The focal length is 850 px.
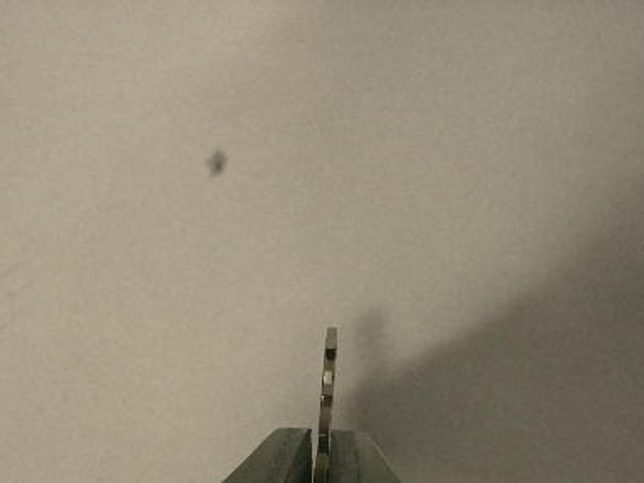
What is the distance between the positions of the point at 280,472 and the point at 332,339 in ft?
0.117

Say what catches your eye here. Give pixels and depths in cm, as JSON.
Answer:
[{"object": "key", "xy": [326, 396], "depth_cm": 14.6}]

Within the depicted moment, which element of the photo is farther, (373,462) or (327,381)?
(327,381)

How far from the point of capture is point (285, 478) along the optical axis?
0.378ft

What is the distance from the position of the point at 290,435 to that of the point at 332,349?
1.7cm

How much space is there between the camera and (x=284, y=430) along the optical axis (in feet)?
0.465

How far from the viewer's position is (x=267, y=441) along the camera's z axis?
133 millimetres

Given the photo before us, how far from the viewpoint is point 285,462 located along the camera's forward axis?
12.2cm

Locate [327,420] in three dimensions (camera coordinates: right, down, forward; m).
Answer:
(0.001, 0.030, 0.145)

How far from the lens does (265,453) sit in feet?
0.415

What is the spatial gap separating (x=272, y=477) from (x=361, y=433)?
0.027 metres

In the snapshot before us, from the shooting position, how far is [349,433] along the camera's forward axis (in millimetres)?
138

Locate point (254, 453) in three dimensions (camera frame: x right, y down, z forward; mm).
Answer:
(-10, 32, 127)

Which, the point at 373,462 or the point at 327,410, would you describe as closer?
the point at 373,462

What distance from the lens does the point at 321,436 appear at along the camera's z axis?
14.3 centimetres

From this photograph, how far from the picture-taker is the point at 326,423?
0.474 feet

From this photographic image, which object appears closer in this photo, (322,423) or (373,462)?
(373,462)
